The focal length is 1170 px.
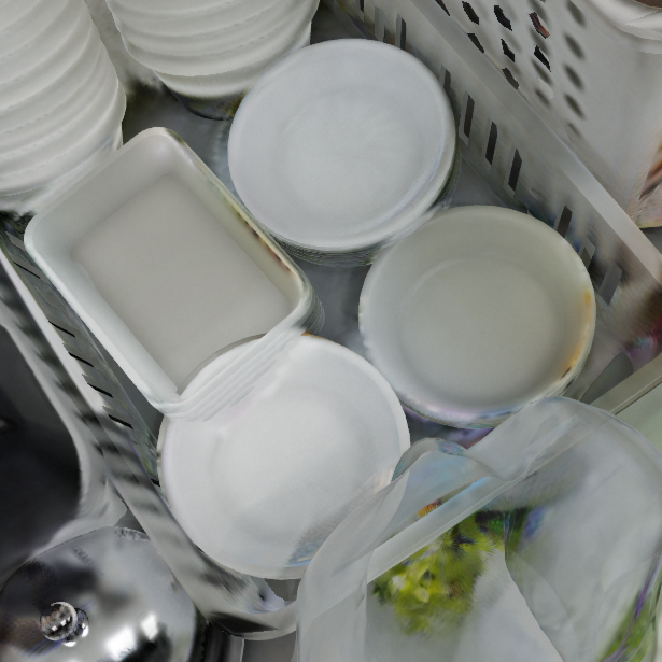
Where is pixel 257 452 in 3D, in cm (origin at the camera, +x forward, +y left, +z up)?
(36.7, 2.3, -3.8)

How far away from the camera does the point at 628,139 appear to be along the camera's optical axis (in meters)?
0.320

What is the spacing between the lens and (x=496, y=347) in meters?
0.376

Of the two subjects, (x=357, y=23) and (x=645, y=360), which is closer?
(x=645, y=360)

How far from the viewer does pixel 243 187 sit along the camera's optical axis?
0.385 meters

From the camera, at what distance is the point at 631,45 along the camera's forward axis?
0.261 m

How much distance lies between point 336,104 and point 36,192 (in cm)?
10.4

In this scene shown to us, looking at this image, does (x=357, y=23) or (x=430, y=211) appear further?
(x=357, y=23)

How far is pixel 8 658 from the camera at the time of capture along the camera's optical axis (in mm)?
337

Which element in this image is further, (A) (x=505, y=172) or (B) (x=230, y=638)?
(A) (x=505, y=172)

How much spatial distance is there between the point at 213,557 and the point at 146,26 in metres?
0.171

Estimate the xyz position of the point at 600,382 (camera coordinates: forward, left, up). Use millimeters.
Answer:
(374, -87, -17)

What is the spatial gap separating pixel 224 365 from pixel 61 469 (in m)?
0.063

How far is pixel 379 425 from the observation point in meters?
0.359

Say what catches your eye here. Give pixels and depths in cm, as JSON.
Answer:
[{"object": "white rectangular dish", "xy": [163, 229], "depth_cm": 38.7}]

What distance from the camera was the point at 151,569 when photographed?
1.132ft

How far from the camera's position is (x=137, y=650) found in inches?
13.09

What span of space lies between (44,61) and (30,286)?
0.072 m
